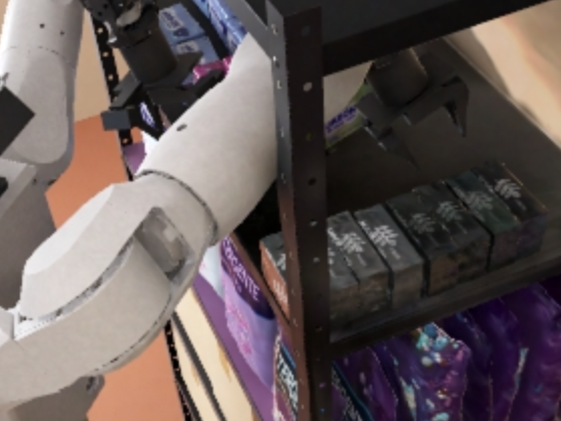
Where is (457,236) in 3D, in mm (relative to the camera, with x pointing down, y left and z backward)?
(29, -187, -1025)

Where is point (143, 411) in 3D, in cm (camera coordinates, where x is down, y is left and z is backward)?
(61.4, 41.6, -280.6)

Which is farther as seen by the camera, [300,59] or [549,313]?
[549,313]

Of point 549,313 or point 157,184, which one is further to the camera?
point 549,313

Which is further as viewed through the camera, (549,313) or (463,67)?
(463,67)

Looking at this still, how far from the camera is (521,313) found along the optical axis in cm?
121.0

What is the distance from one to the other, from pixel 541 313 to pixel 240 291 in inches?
15.62

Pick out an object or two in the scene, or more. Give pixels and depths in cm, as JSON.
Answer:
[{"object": "black soap bar", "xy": [529, 222], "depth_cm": 104.4}]

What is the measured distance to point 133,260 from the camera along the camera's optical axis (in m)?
0.733

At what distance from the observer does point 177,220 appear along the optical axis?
0.780 m

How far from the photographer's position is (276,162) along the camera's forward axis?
853 mm

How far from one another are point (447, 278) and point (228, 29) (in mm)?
535

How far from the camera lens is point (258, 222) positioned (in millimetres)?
1151

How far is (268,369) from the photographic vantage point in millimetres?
1363

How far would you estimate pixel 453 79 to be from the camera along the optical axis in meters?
1.055

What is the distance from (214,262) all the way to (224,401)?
0.416 meters

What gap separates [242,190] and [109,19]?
348 mm

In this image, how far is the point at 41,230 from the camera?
3.547ft
